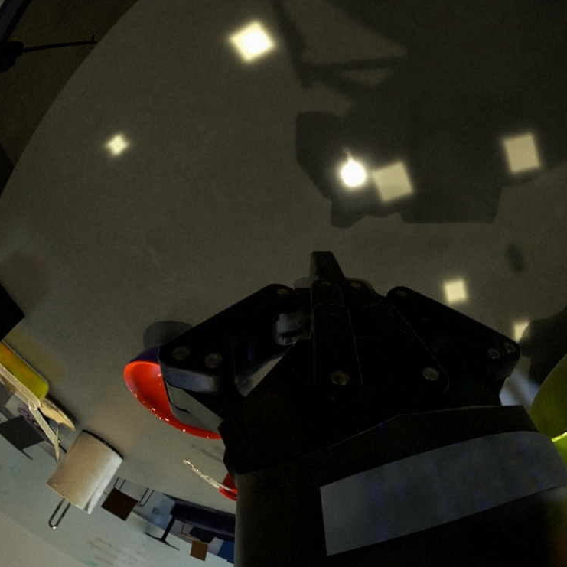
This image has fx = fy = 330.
Which is more close to camera, the white paper towel roll near (87,461) or the spot at (444,315)?
=> spot at (444,315)
Which is more close to camera, the spot at (449,105) or the yellow plastic container near (15,369)?
=> spot at (449,105)
Which is more close to camera, the spot at (464,101) or the spot at (375,328)?
=> spot at (375,328)
